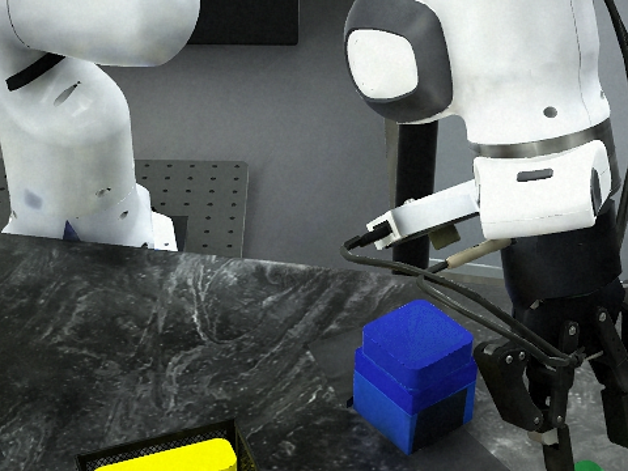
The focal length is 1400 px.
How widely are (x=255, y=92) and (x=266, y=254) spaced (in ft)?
1.120

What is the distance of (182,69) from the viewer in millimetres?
1789

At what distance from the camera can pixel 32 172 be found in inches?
46.13

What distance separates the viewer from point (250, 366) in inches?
42.18

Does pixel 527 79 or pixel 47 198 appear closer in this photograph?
pixel 527 79

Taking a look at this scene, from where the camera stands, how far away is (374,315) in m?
1.123

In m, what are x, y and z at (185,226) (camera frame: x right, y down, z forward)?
(-0.130, -0.009, 1.418)

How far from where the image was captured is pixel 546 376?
88.0cm

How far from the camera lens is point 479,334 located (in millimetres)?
1105

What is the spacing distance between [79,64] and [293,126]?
1.697 ft

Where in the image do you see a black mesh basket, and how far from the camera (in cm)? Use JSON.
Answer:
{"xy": [232, 427], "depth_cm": 94.1}

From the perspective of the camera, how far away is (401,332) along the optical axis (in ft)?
3.234

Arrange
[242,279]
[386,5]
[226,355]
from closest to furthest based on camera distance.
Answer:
[386,5] < [226,355] < [242,279]

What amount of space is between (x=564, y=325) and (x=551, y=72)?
16.3cm

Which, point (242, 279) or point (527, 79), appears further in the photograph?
point (242, 279)

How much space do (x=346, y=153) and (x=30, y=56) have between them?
0.553 m

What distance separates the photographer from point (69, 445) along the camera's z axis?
1.001 meters

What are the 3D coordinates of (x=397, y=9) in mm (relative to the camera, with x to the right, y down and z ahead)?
(51, -138, 854)

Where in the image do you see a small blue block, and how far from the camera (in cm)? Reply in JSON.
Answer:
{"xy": [416, 330], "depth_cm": 98.8}
